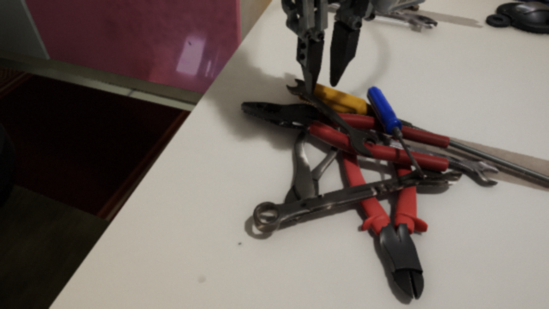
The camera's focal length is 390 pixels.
- Depth to the red handled combination pliers located at [296, 119], please. (in inches) Round it. Reply in plain English.
- Close to 14 inches.
- How much distance separates the camera from the point at [409, 230] (inches)? Round it. Reply in plain English.
- 11 inches, roughly.
- What's the depth of the large dark open spanner located at [363, 151] in this frame (inches)? Round it. Reply in plain English.
- Close to 13 inches.
- What is the depth value of the slip joint pliers located at [305, 179] (inches)? Round it. Reply in plain English.
- That's 13 inches.
- How far does the blue handled screwdriver located at [389, 125] lie from the point of view of this shot (inches)? Round it. Reply in plain English.
- I'd estimate 13 inches.
- The red handled side cutters located at [395, 251] is how far from the camera (inches)? Round it. Reply in plain English.
- The red handled side cutters located at [395, 251] sits about 11 inches away.
